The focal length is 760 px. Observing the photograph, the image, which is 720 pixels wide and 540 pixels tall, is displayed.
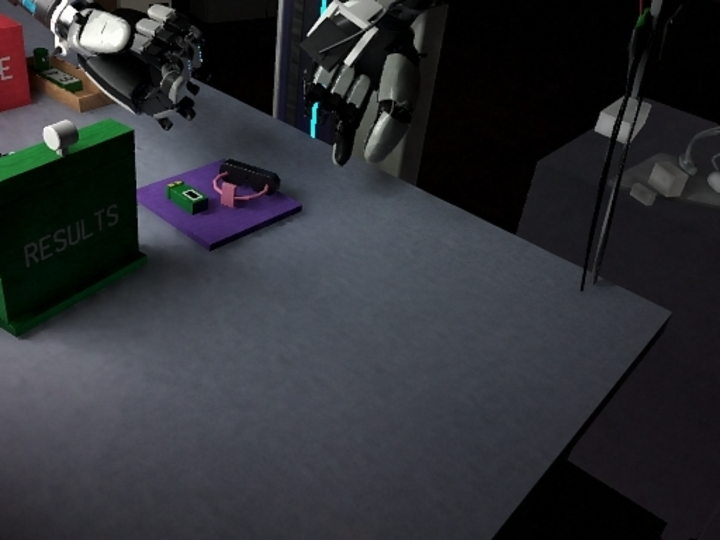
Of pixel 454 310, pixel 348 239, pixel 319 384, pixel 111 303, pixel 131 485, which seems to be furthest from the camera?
pixel 348 239

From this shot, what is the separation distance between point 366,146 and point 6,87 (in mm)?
442

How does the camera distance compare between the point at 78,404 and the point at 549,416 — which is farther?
the point at 549,416

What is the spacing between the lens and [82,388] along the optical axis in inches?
21.66

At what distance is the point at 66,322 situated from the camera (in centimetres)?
60.5

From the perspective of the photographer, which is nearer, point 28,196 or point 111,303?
point 28,196

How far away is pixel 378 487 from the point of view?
1.686 ft

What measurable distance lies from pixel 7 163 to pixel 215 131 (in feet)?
1.296

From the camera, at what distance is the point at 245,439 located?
1.746ft

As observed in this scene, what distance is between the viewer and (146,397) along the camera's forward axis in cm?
55.2

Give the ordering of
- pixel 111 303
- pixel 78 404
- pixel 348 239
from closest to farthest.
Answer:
pixel 78 404
pixel 111 303
pixel 348 239

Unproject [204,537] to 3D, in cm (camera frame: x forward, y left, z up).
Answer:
(46.4, 9.5, -16.4)

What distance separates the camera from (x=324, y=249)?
29.15 inches

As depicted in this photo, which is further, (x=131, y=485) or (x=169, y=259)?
(x=169, y=259)

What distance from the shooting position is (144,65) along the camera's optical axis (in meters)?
0.743

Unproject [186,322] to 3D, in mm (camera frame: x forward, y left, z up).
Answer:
(625, 143, -43)

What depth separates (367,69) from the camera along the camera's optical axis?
2.571ft

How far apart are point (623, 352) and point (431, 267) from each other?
192 millimetres

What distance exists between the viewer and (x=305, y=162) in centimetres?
88.4

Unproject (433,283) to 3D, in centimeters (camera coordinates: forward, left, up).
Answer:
(71.9, -7.0, -1.3)

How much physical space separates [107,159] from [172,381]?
0.601 ft

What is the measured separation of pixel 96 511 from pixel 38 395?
0.113m

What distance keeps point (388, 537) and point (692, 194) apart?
3.139 ft
